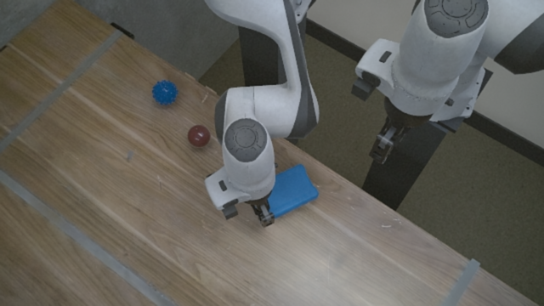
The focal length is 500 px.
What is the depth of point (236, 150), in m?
0.790
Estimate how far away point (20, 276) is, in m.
1.067
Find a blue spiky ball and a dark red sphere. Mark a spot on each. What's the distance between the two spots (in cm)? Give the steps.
Blue spiky ball: at (170, 91), depth: about 119.9 cm
Dark red sphere: at (202, 134), depth: about 114.8 cm
Gap in the image plane: about 13.6 cm
Depth gap = 119.9 - 114.8 = 5.1 cm
Total distance = sqrt(gap in the image plane^2 + depth gap^2) = sqrt(13.6^2 + 5.1^2) = 14.5 cm
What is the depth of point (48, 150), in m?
1.193
